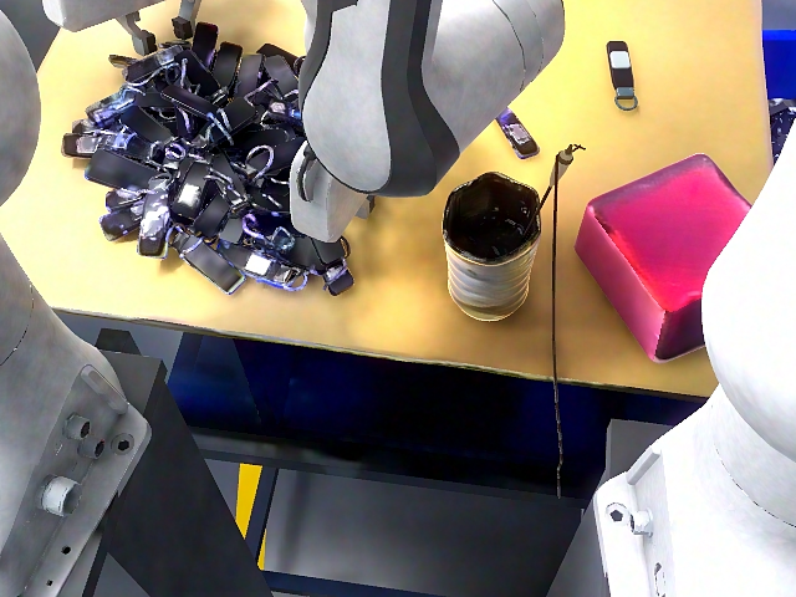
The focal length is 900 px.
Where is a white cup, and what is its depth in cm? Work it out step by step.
Location: (485, 270)
Edge pixels: (491, 171), (491, 320)
Size in the image = 320 - 171 = 149 px
Actual size: about 11.2 cm
Distance = focal length * actual size / size in the image = 900 * 11.2 / 149 = 67.7 cm
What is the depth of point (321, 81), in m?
0.480
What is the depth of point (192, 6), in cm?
84.5
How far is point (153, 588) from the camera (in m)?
0.762
